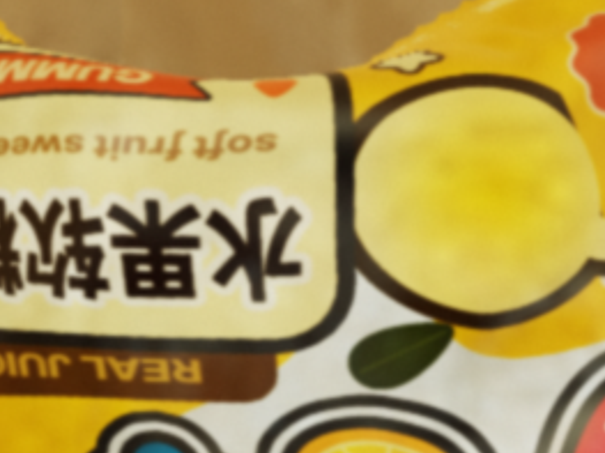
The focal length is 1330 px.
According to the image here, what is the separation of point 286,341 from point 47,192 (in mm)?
22

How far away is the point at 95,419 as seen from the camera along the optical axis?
0.11m

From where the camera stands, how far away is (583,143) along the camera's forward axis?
0.339 ft

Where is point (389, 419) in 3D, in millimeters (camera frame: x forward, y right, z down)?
(107, 7, 16)

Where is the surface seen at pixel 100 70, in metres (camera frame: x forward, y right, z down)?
(0.103, -0.016, -0.012)

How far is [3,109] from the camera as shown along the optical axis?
0.10 metres

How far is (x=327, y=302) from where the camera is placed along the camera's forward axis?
0.341 ft

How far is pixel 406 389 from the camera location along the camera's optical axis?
106 mm

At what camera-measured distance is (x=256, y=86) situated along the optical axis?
102 millimetres

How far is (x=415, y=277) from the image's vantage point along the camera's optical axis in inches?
4.08

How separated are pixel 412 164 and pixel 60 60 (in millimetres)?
29

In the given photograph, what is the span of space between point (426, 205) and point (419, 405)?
1.7 centimetres

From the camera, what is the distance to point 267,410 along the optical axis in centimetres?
10.7

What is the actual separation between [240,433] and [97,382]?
0.040ft

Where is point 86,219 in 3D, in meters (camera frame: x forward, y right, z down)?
(0.103, -0.017, -0.001)

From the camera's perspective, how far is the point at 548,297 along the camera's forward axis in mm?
104

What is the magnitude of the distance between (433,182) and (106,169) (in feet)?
0.08
